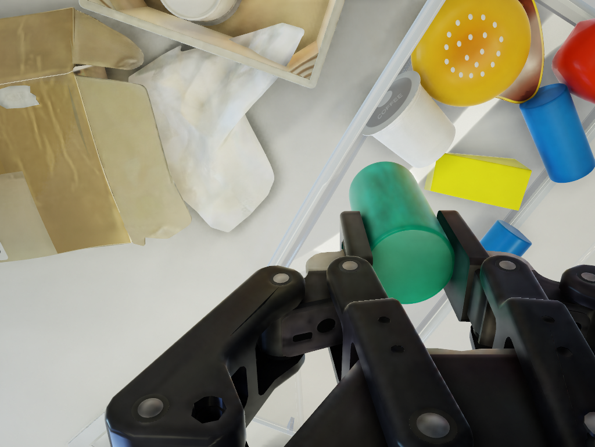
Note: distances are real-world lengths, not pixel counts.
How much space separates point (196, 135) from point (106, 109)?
57 mm

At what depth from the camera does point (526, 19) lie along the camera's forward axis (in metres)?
0.280

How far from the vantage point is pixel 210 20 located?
29.9cm

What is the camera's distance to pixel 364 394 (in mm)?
87

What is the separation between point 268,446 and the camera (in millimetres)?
480

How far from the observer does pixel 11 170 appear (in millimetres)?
298

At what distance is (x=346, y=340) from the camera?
0.347ft

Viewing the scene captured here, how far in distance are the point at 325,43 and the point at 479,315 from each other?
178 millimetres

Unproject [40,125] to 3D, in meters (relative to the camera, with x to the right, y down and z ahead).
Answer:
(-0.154, -0.059, 0.285)

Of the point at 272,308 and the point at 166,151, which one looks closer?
the point at 272,308

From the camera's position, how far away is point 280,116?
334mm

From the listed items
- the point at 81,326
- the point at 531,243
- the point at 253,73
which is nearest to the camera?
the point at 253,73

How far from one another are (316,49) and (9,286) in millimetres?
320

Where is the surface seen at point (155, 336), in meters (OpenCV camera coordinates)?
(-0.126, 0.100, 0.420)

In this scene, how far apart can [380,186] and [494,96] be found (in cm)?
17.3

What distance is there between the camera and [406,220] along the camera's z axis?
145 mm

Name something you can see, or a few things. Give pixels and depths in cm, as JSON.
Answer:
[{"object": "yellow block", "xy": [514, 176], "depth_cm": 32.3}, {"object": "blue cylinder", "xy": [548, 135], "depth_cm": 30.6}]

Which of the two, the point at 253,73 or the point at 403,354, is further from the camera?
the point at 253,73
